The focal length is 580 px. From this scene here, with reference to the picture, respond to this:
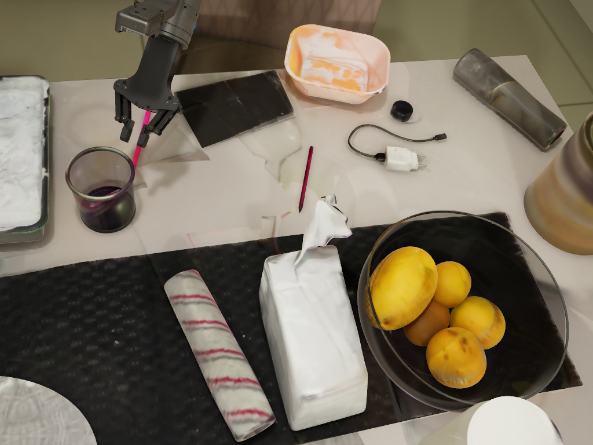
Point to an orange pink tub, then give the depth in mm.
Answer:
(341, 70), 1128 mm

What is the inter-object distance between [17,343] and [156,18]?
17.78 inches

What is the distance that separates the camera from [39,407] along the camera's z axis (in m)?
0.723

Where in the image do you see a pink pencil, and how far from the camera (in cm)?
(300, 207), 94.4 cm

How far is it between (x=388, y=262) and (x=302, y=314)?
0.148 meters

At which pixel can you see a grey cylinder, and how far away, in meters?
(517, 102), 1.086 meters

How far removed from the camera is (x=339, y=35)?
1108 mm

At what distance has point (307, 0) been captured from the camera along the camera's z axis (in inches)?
58.60

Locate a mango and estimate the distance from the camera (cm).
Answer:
(458, 355), 76.2 cm

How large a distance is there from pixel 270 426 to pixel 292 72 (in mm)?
592

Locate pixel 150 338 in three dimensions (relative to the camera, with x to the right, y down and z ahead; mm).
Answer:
(-198, 158, 793)

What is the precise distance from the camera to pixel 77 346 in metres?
0.773

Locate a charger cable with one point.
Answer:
(380,155)

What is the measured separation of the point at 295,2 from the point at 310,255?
927mm

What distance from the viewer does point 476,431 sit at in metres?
0.597

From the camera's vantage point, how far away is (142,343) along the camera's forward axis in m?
0.788

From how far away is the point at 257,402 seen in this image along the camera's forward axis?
0.717 metres

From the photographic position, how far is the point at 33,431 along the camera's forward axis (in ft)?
2.320

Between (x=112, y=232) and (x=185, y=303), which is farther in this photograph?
(x=112, y=232)

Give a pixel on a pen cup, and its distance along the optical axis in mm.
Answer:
(88,189), 888 mm

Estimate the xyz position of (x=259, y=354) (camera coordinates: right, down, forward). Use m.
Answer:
(-0.051, 0.182, 0.805)

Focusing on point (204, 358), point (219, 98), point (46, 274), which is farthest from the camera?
point (219, 98)

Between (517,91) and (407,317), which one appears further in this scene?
(517,91)
